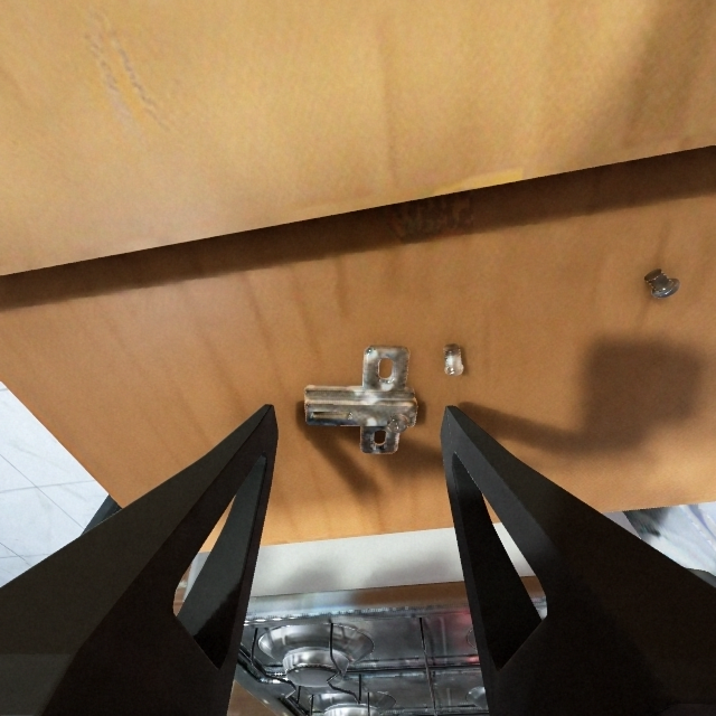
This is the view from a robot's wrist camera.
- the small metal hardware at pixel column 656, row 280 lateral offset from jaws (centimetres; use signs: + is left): -8
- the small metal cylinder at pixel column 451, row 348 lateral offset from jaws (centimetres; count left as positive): -3
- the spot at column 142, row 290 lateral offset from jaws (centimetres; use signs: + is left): +6
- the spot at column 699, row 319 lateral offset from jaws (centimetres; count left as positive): -10
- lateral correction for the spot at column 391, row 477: right
